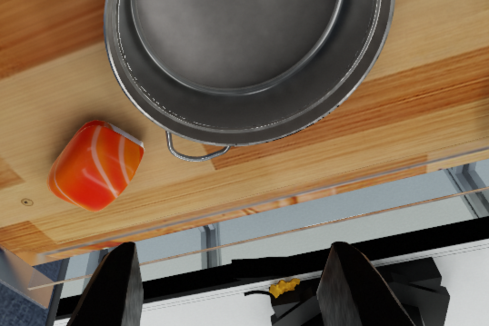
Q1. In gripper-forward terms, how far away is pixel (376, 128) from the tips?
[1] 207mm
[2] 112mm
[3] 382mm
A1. 2

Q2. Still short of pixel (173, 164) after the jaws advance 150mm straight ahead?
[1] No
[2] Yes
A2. 1

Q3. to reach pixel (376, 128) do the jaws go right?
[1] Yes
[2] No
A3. 1

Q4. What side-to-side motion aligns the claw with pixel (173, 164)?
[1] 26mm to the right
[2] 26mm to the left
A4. 2

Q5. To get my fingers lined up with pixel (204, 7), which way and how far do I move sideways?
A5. 8mm to the left

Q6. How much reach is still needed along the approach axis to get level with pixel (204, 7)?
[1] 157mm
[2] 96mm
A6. 2

